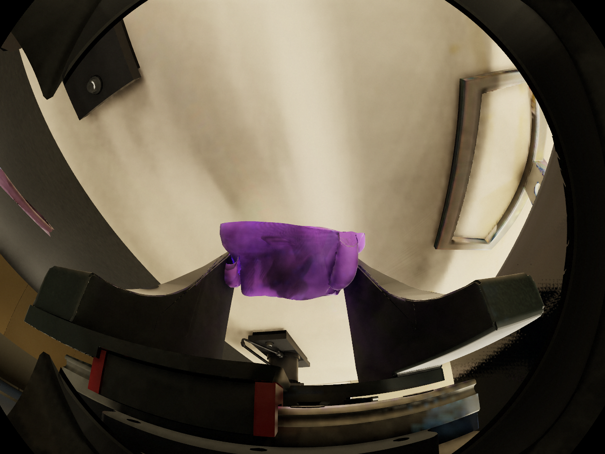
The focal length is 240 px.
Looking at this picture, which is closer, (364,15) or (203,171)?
(364,15)

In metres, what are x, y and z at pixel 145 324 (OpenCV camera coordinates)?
(-0.043, 0.027, 0.053)

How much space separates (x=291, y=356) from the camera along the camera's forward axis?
0.442 m

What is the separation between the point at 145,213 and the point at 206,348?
0.199 metres

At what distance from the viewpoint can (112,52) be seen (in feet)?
0.333

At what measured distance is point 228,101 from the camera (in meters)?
0.159

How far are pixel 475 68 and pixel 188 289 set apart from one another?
24.4cm

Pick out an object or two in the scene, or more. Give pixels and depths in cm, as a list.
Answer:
- purple cloth (276, 266): 12.5 cm

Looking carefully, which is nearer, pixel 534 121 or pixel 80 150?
pixel 534 121

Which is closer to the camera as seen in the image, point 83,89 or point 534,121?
point 83,89

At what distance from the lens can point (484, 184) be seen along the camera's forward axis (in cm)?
20.7

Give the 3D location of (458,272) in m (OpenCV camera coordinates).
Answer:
(0.238, 0.069, 0.312)

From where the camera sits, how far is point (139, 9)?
0.097 metres

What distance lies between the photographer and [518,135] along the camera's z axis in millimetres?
165

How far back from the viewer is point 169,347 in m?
0.064

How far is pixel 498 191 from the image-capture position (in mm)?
213

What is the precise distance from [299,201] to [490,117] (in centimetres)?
20.2

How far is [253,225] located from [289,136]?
0.311ft
